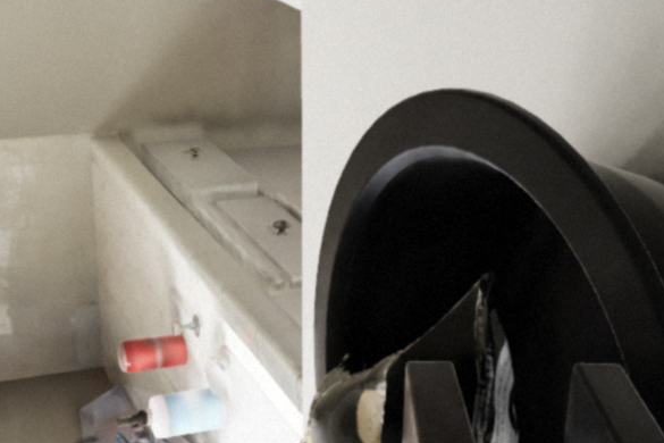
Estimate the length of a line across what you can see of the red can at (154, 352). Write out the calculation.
Actual size ~ 12.0 cm
Endpoints: (118, 357), (187, 348)
Size in pixels = sqrt((187 - 118)**2 + (357 - 348)**2) = 70 px
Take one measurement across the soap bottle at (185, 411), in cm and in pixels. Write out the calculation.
Actual size ~ 17.6 cm
Endpoints: (115, 424), (227, 405)
Size in pixels = sqrt((227 - 115)**2 + (424 - 405)**2) = 114 px
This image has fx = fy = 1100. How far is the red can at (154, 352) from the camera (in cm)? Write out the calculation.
Distance = focal length * actual size / size in pixels = 1100 * 12.0 / 70 = 188.6 cm
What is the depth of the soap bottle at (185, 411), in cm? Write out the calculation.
Distance = focal length * actual size / size in pixels = 1100 * 17.6 / 114 = 169.8 cm
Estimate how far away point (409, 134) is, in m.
0.274
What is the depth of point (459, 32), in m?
0.353
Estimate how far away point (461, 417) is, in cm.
14.8
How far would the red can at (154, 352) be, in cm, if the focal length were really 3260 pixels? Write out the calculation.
Distance = focal length * actual size / size in pixels = 3260 * 12.0 / 70 = 558.9 cm
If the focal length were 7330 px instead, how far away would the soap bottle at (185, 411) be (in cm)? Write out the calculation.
Distance = focal length * actual size / size in pixels = 7330 * 17.6 / 114 = 1131.6 cm
